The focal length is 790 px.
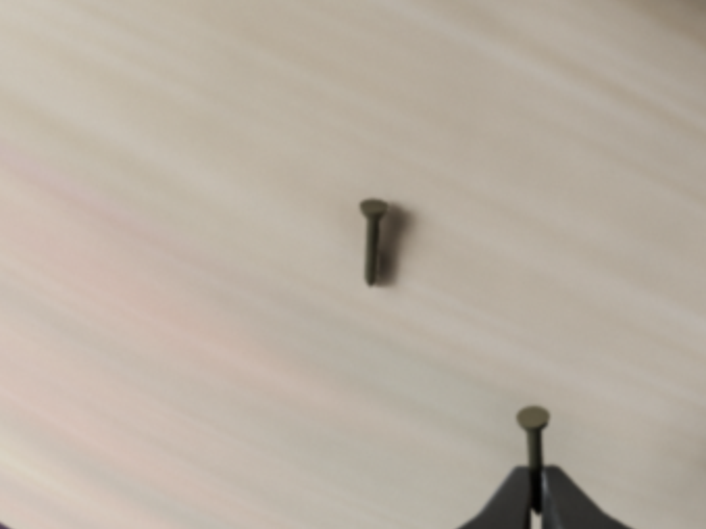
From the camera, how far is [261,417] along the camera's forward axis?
0.19 meters

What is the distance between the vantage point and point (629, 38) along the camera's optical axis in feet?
0.44

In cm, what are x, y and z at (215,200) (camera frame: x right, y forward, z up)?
(-3.0, 16.7, 1.3)

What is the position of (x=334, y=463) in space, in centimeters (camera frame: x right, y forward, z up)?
(-0.6, 19.1, -4.9)

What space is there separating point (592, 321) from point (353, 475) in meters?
0.07

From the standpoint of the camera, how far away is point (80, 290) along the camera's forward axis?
0.609 feet

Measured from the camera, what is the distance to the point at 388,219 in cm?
16.0

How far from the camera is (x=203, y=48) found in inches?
6.03

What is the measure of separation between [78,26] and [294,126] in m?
0.05

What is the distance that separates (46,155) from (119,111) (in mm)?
24

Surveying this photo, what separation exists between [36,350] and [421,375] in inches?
4.03

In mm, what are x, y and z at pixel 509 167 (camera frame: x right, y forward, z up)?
(30, 150, 19)

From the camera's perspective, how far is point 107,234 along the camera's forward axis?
17.7 cm

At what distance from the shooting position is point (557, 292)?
0.16 metres

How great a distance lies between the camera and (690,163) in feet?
0.46

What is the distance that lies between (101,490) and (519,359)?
12.8cm

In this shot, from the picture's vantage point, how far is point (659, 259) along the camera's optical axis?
151 millimetres
